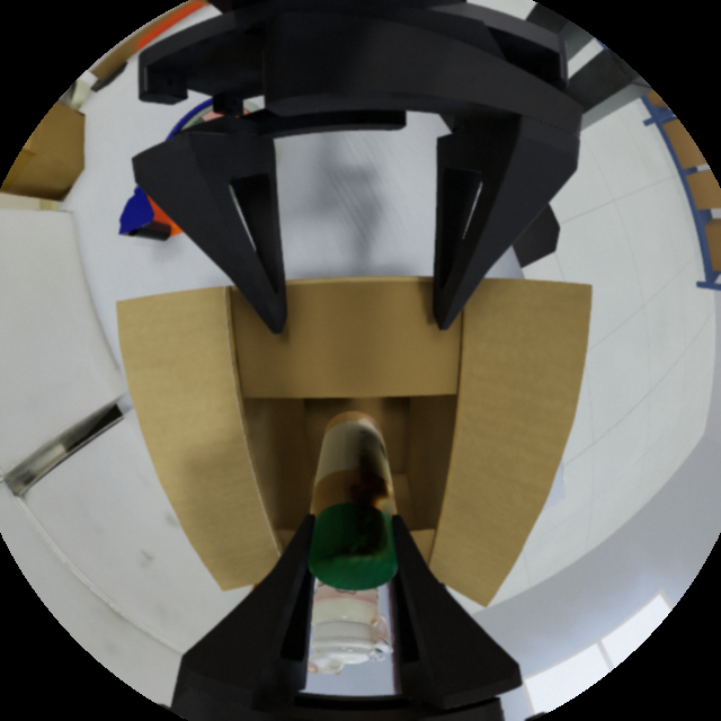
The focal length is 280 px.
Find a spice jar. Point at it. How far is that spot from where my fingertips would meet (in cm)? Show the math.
Where the fingertips would meet: at (353, 522), depth ~ 9.9 cm
Spice jar: at (365, 478), depth ~ 10.6 cm
Forward = object depth - fingertip depth = 10.6 - 9.9 = 0.7 cm
Right of the fingertips ~ 0.5 cm
Down from the fingertips ~ -1.8 cm
Total distance = sqrt(forward**2 + right**2 + down**2) = sqrt(0.7**2 + 0.5**2 + (-1.8)**2) = 2.0 cm
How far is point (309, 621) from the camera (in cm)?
7.0
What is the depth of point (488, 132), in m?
0.047
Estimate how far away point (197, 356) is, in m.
0.105
